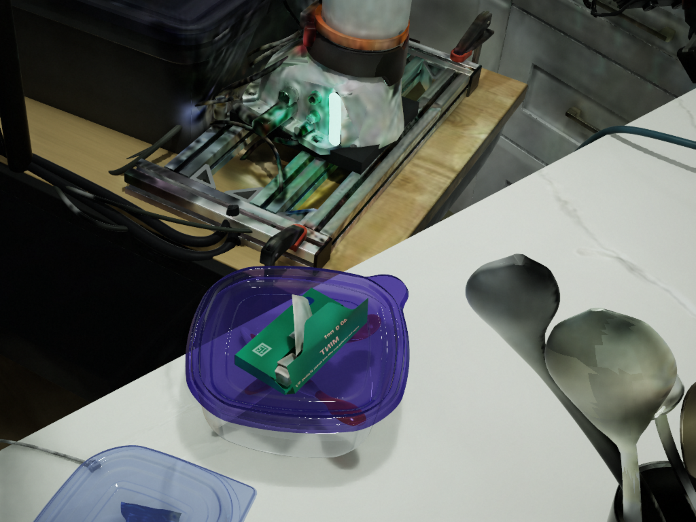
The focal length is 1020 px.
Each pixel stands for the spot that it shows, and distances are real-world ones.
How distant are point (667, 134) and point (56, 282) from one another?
1.185m

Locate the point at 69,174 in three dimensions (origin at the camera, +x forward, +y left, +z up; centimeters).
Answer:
(129.6, 35.4, 11.0)

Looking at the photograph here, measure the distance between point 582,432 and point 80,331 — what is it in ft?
3.830

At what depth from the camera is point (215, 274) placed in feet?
4.000

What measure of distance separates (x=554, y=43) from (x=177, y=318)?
848 mm

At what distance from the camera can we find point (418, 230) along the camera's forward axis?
1323 mm

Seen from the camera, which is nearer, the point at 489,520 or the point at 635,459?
the point at 635,459

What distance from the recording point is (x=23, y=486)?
0.752m

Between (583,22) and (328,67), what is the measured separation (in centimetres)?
68.2

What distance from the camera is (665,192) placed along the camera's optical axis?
1.081m

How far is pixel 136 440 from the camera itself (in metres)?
0.791

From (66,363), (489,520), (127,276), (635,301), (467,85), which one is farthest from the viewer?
(127,276)

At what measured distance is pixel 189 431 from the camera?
2.628 ft

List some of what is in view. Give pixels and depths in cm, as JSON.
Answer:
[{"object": "green box", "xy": [308, 346], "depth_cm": 75.9}, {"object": "clear container", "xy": [326, 442], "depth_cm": 76.4}, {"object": "large steel spoon", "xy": [616, 359], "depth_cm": 51.2}, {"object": "dark grey spoon", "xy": [526, 308], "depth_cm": 50.5}]

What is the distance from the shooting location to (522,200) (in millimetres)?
1053

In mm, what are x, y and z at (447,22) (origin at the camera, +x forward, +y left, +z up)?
(2053, -200, 481)

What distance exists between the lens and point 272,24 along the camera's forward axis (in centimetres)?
140.2

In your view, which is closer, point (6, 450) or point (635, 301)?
point (6, 450)
